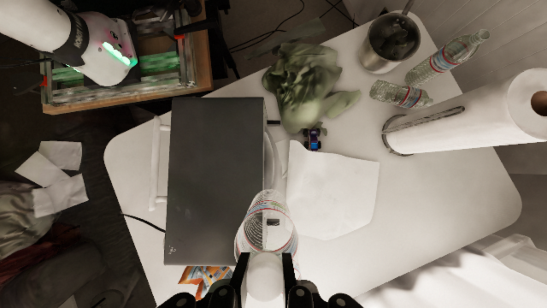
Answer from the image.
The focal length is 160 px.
1. Depth-wise, which is further back, the white paper towel sheet at pixel (313, 193) or the spot at (65, 244)?
spot at (65, 244)
2. how far is the green cloth at pixel (312, 71) from the clear water bottle at pixel (256, 228) in real life
In cm, please. Number only.
49.8
3. How far off is the green cloth at pixel (312, 71) from whoever took this picture, in cm? Number only.
50.1
4. So how much further back is the paper towel roll at pixel (494, 103) than the clear water bottle at pixel (256, 228), then, in cm? Number only.
12.9
5. Camera-to-dark grey mini oven at pixel (205, 133) range, in cm? Number only.
34.9
6. Camera-to-spot at (119, 5) range, in cm? Number only.
53.3
